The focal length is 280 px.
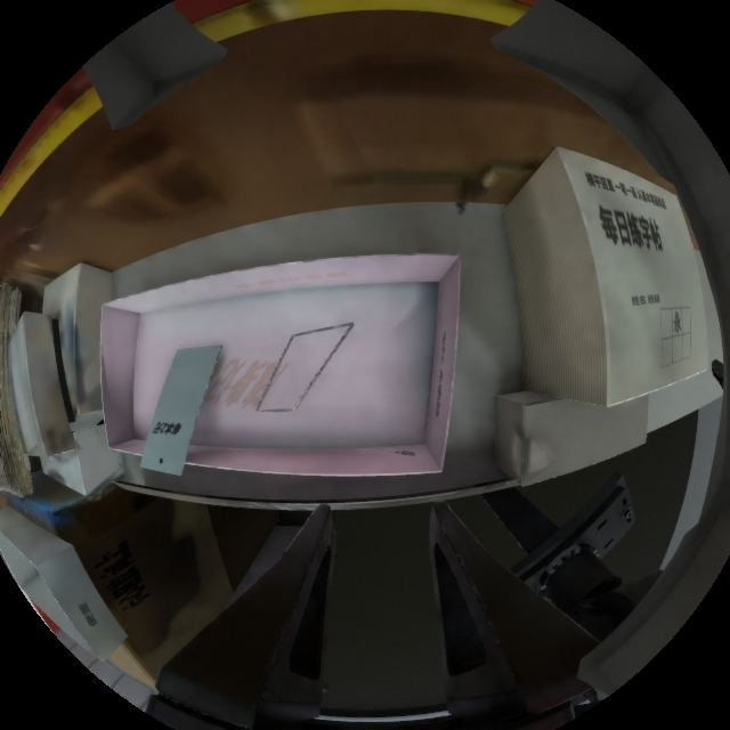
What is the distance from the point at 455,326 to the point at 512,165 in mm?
167

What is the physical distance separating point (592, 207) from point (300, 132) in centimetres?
21.4

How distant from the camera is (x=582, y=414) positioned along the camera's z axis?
0.643 feet

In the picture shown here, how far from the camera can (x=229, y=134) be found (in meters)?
0.133

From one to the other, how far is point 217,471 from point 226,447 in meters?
0.036

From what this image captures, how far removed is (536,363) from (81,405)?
0.501m

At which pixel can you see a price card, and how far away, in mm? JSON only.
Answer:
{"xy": [165, 453], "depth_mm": 215}

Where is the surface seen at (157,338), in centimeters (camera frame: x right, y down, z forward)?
(-24.3, -3.1, 27.0)

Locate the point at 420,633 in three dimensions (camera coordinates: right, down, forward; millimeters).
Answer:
(275, 1334, 939)

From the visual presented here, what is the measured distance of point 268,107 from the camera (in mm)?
118

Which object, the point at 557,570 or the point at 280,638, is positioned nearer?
the point at 280,638

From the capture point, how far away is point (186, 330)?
269mm

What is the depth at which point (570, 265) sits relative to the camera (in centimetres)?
16.2

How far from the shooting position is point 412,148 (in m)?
0.176

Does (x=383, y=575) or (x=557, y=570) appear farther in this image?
(x=383, y=575)

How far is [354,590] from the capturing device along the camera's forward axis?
94.9 cm

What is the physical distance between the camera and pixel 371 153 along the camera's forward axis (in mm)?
181

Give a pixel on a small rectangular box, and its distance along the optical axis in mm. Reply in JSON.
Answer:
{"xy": [55, 429], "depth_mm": 173}

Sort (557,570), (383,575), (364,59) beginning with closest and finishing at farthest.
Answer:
(364,59) → (557,570) → (383,575)

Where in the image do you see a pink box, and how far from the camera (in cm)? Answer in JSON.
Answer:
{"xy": [321, 395], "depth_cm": 26.4}
